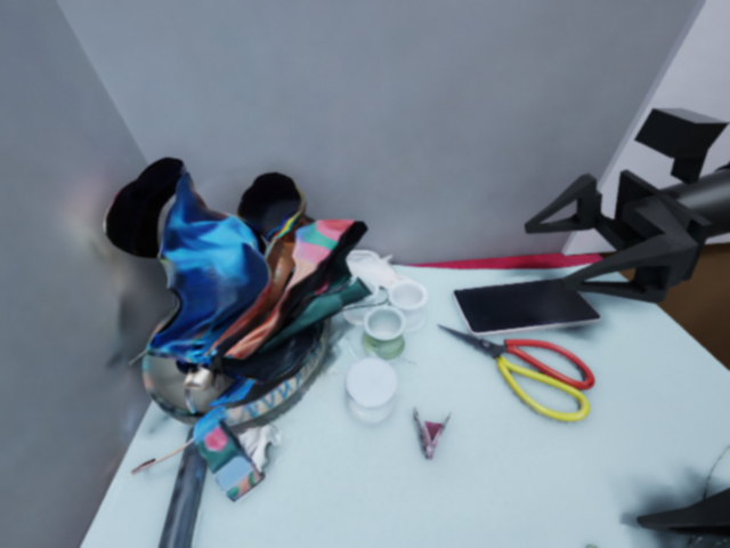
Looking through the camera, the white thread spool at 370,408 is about 10.0 in away.
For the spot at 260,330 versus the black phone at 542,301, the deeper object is the black phone at 542,301.
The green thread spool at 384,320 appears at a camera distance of 13.3 in.
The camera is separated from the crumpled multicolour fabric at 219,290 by 9.1 in.
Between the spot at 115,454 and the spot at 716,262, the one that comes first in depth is the spot at 115,454.
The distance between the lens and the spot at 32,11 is 8.4 in.
